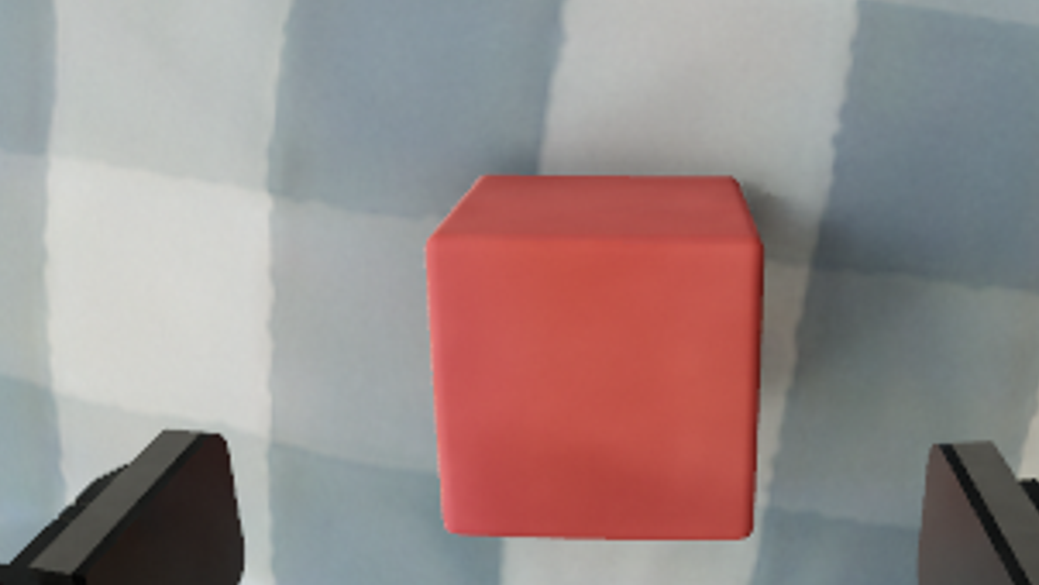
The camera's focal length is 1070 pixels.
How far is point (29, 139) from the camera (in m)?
0.201
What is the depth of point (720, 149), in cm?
20.2
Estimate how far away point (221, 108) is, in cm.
20.0
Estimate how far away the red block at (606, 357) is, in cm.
15.9
